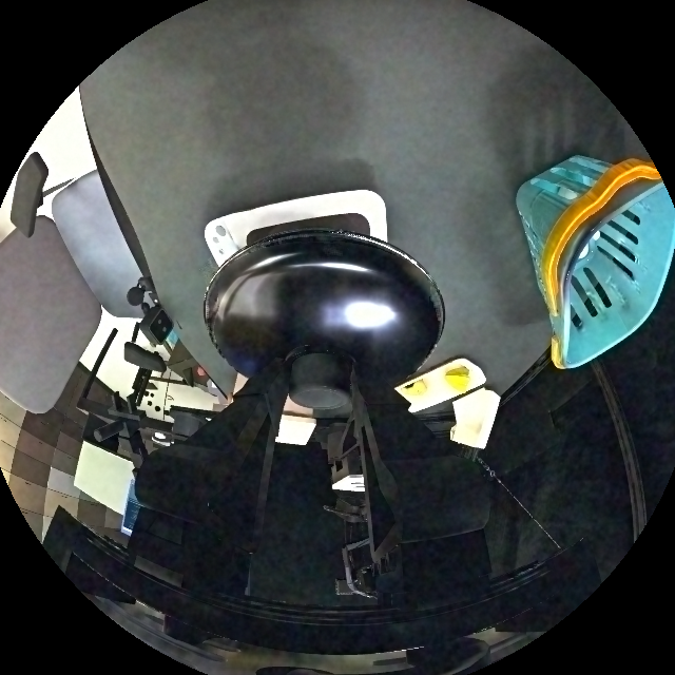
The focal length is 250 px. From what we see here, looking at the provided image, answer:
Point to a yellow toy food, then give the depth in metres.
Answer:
[457,375], 0.429 metres

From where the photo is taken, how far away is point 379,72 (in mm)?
114

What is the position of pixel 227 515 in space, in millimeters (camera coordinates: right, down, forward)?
(-39, 63, 67)

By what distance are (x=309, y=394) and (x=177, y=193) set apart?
0.824 ft

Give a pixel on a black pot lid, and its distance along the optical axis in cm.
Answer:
(389, 311), 8.9 cm

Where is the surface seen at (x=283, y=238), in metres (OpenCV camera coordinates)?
(-0.018, -0.033, 0.077)

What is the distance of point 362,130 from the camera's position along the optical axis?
6.25 inches

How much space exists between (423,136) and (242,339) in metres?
0.218

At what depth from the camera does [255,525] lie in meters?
0.067

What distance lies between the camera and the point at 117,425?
33.9 centimetres

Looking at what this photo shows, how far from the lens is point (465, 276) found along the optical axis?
0.281m

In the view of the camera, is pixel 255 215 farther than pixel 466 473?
Yes

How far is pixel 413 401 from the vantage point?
565 millimetres

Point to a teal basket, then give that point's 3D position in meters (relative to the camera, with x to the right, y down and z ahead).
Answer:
(548, 225), at (0.172, -0.091, 0.136)

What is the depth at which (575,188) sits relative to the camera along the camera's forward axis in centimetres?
11.1

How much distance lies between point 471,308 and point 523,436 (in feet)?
1.443

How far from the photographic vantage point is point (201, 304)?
0.321 meters

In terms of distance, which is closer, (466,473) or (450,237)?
(466,473)

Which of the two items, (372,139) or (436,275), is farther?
(436,275)

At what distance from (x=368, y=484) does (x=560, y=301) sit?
0.201 m
